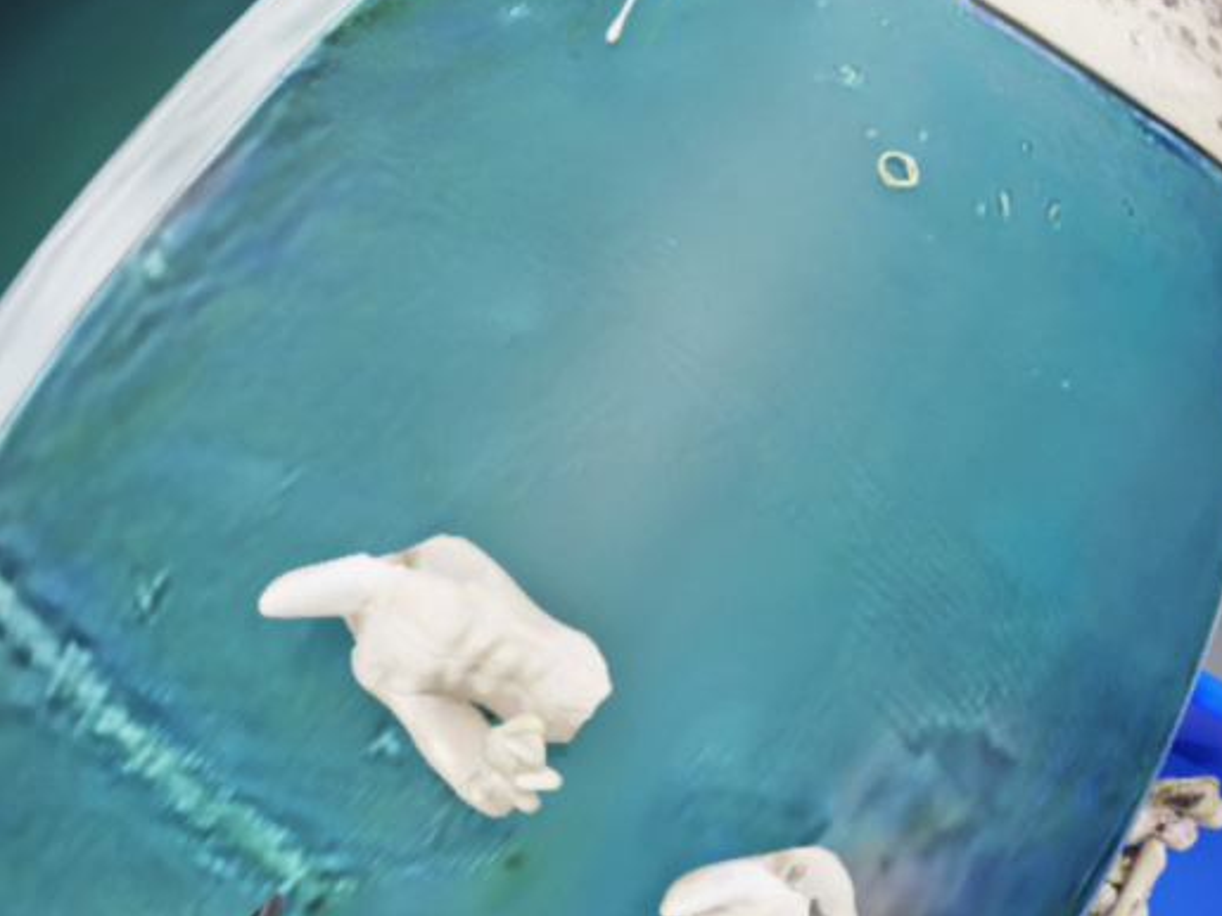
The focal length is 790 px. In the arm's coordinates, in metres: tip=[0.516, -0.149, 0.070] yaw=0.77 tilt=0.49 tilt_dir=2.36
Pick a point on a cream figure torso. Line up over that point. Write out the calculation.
Cream figure torso: pixel (475, 627)
Spot straight below the gripper: (556, 796)
Gap right in the image ≈ -0.018 m
Gap up in the image ≈ 0.048 m
Image right, in the arm's axes = (cos(yaw), sin(yaw)) = (cos(0.77), sin(0.77)) = (0.718, 0.696)
Image up, in the arm's axes = (-sin(yaw), cos(yaw)) = (-0.696, 0.718)
Move = gap right · image right + gap up · image up = -0.018 · (0.718, 0.696) + 0.048 · (-0.696, 0.718) = (-0.046, 0.022) m
Goal = tip + move = (0.516, -0.149) + (-0.046, 0.022) = (0.470, -0.127) m
Distance to move = √((-0.046)² + 0.022²) = 0.051 m
Already lined up (within 0.02 m)? 0.051 ≥ 0.02, so no
